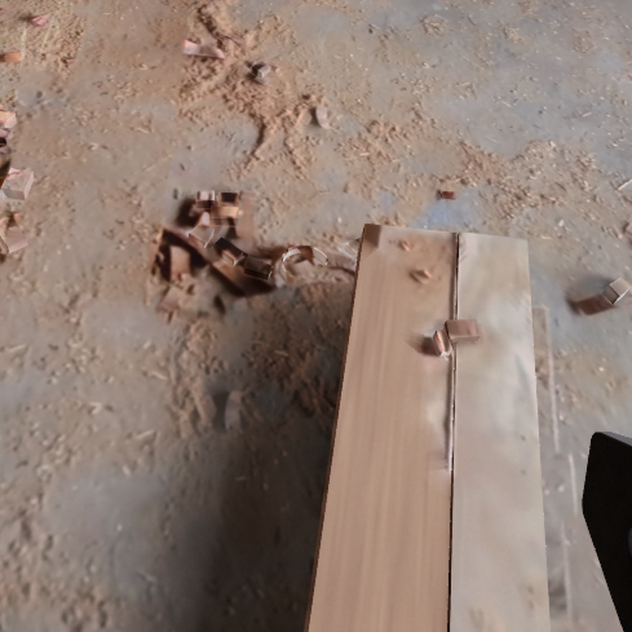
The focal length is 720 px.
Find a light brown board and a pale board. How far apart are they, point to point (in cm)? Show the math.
Light brown board: at (390, 472), depth ≈ 57.6 cm
Pale board: at (503, 421), depth ≈ 61.9 cm
Difference in the image plane ≈ 10.7 cm
Depth difference = 61.9 - 57.6 = 4.3 cm
Total distance = √(difference in the image plane² + depth difference²) = √(10.7² + 4.3²) = 11.5 cm
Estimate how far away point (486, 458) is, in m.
0.595
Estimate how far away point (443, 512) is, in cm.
56.2
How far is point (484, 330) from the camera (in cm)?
67.7
